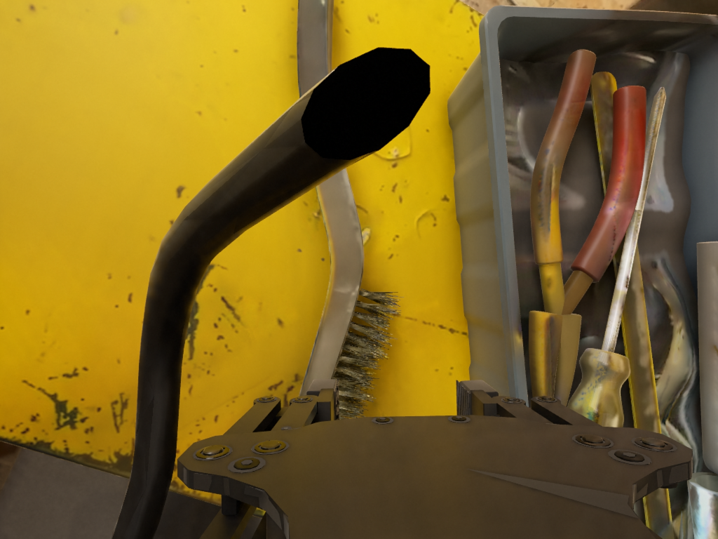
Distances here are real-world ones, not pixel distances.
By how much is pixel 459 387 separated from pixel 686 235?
234 mm

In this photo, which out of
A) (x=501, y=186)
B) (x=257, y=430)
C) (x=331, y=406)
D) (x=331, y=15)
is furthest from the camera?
(x=331, y=15)

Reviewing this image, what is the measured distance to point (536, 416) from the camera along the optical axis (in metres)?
0.106

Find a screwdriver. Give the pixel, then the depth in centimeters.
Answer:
[606,368], 22.2 centimeters

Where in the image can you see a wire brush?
(345, 288)

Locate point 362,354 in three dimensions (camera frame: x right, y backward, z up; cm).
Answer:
(0.2, -25.5, -5.1)

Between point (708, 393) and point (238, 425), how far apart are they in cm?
27.7

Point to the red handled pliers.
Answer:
(549, 333)

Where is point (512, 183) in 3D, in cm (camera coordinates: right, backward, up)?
(8.8, -24.4, 4.9)

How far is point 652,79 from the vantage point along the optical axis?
0.859 ft

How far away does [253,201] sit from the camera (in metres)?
0.021

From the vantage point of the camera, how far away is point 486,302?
0.850 ft

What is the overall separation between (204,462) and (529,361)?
202 mm

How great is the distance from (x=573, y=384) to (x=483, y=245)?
99mm

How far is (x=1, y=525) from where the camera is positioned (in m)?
0.512

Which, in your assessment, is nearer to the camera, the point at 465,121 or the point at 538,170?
the point at 538,170

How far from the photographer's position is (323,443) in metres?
0.080

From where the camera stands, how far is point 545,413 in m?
0.112

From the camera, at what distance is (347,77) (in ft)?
0.058

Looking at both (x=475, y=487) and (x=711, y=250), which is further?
(x=711, y=250)
